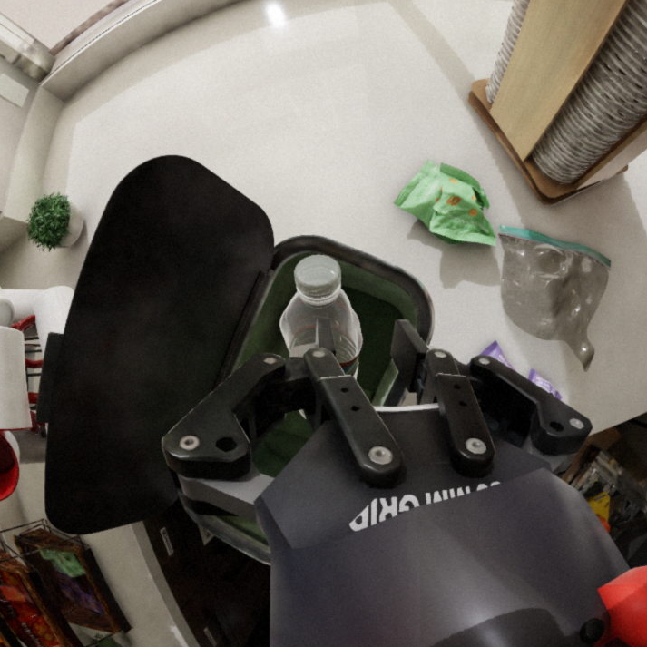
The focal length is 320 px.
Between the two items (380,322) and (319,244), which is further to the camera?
(380,322)

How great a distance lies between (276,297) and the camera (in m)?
0.247

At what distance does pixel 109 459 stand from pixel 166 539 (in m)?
0.629

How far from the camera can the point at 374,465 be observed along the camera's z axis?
0.221ft

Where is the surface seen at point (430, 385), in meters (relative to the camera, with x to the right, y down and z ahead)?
(0.039, 0.022, 0.112)

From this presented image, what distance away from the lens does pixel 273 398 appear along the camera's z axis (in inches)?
4.65

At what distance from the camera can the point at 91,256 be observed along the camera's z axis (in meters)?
0.108

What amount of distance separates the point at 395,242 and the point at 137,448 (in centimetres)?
36.7

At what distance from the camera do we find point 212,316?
0.181 meters

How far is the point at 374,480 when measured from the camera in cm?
6.7

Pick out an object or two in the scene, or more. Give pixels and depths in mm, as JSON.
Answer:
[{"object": "clear plastic bag", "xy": [553, 285], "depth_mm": 320}, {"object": "small potted plant", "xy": [59, 220], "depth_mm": 454}, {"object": "green snack packet", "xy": [465, 191], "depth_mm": 349}]

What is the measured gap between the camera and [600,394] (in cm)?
34.2

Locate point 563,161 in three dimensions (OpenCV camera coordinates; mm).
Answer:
(305, -202, 294)

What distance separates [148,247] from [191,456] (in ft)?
0.334

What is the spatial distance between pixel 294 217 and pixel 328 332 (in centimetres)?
32.8

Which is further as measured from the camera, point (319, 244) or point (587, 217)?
point (587, 217)

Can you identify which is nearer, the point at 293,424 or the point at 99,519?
the point at 99,519

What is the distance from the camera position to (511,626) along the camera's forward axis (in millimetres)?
20
